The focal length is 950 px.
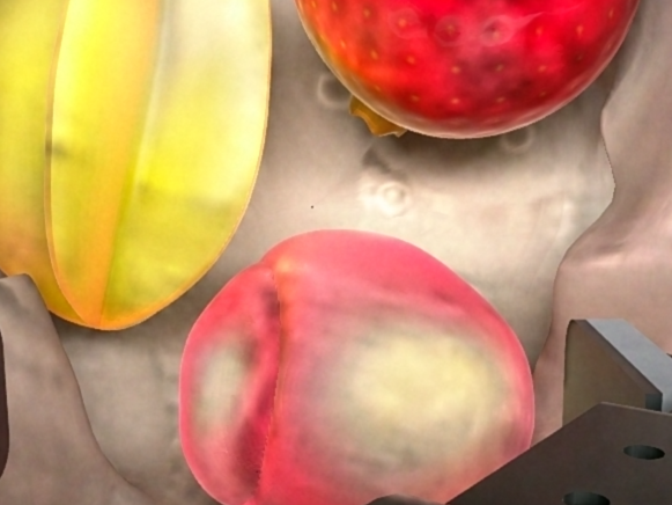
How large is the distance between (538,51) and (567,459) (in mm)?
137

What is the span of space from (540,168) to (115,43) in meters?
0.11

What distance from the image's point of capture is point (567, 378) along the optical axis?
12.5cm

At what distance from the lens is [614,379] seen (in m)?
0.10

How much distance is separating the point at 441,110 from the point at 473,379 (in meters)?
0.06

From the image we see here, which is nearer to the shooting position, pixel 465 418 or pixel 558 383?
pixel 465 418

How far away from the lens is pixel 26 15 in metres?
0.20

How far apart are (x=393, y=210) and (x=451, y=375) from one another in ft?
0.26

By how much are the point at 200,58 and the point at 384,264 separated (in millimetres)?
57

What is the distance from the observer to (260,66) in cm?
19.3

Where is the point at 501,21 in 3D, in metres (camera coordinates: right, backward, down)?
(0.031, -0.177, -0.043)

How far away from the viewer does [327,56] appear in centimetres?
20.1

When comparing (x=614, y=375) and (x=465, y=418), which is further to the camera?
(x=465, y=418)

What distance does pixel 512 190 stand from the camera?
0.783 feet

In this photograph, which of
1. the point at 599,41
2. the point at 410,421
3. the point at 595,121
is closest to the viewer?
the point at 410,421

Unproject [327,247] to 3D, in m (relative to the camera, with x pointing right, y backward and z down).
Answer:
(-0.002, -0.185, -0.001)

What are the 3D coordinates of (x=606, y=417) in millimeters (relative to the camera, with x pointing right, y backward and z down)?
(18, -63, 11)

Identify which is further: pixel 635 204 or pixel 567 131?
pixel 567 131

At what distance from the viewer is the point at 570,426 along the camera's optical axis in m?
0.06

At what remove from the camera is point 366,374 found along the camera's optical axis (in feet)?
0.54

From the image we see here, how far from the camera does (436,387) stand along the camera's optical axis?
0.17 meters

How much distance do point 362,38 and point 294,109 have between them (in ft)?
0.19

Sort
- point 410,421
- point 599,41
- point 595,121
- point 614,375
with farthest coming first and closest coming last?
point 595,121 > point 599,41 > point 410,421 > point 614,375
